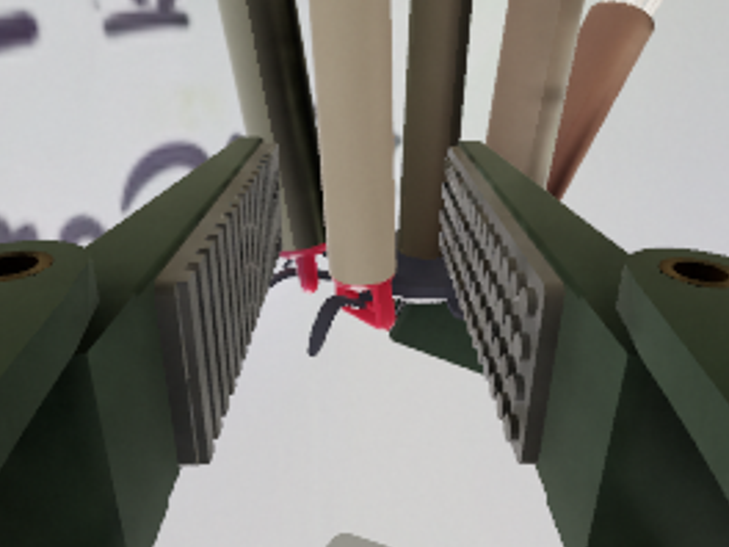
(1) My fingers vs the dark grey handled whisk seen at (260, 40): how far apart, left to right?
Solution: 1.1 inches to the left.
(2) How should the TCP move vertically in its camera image, up or down, to point straight at the beige handled whisk seen at (346, 67)?
Solution: Up, in the camera frame.
(3) how far should the hand go to the side and up or down to be in front of the white wire whisk seen at (608, 40)
Solution: The move is 3.0 inches to the right and 1.1 inches up.
